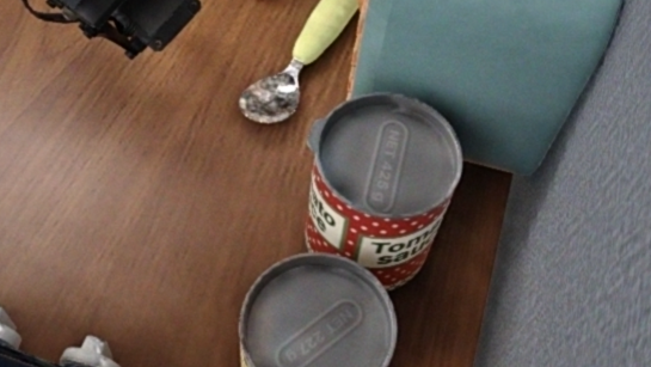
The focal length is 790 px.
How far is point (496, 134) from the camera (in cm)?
39.8
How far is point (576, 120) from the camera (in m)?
0.360
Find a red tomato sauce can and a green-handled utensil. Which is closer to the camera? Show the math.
Red tomato sauce can: at (372, 199), depth ~ 34.6 cm
Green-handled utensil: at (342, 6), depth ~ 48.8 cm
Comparison: 34.6 < 48.8
Answer: red tomato sauce can
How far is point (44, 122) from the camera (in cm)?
43.9
